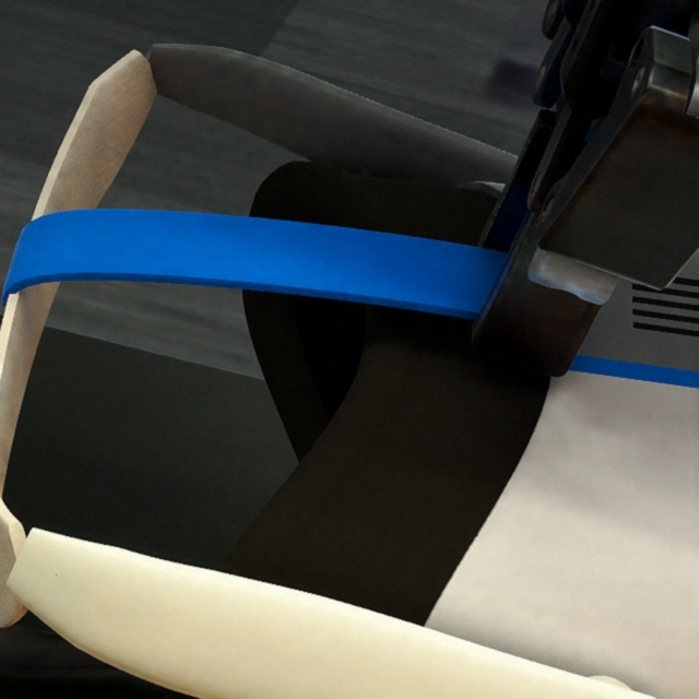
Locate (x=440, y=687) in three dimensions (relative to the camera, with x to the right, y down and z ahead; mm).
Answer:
(17, 64, 541)

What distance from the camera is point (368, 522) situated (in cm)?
56.2

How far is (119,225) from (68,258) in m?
0.016

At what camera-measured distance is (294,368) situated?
0.699 metres

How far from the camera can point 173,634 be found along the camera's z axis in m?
0.531

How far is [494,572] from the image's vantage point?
557mm

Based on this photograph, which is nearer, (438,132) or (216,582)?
(216,582)

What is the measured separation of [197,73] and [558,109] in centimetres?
12.0

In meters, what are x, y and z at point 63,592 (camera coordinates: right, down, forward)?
(-0.053, 0.045, 0.531)

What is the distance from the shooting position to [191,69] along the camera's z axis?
0.685 metres

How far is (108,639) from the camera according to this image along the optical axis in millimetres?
532

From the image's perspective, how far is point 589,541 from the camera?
562 millimetres

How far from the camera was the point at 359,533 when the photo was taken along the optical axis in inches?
22.09

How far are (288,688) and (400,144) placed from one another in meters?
0.190

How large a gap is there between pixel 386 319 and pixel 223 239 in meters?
0.039

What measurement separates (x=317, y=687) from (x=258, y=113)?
197 millimetres

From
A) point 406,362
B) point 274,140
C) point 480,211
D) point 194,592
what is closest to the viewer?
point 194,592

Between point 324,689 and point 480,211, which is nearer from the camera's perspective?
point 324,689

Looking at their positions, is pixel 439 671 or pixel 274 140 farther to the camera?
pixel 274 140

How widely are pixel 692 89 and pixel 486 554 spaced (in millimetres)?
109

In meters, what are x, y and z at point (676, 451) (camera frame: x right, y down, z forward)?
(0.067, 0.021, 0.581)

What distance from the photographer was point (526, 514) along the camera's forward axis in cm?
56.4

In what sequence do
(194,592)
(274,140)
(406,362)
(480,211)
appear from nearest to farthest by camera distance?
(194,592) < (406,362) < (480,211) < (274,140)
